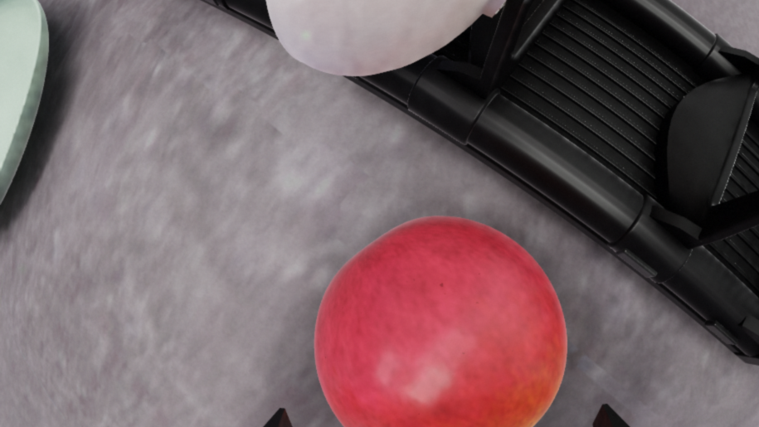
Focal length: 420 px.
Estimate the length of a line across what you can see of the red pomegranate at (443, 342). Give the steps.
Real span ~ 6.6 cm
Endpoints: (314, 342), (567, 342)
Span in the image = 567 - 314 = 253 px
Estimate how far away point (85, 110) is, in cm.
18.2
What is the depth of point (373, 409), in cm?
9.4
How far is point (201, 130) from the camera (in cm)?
17.9
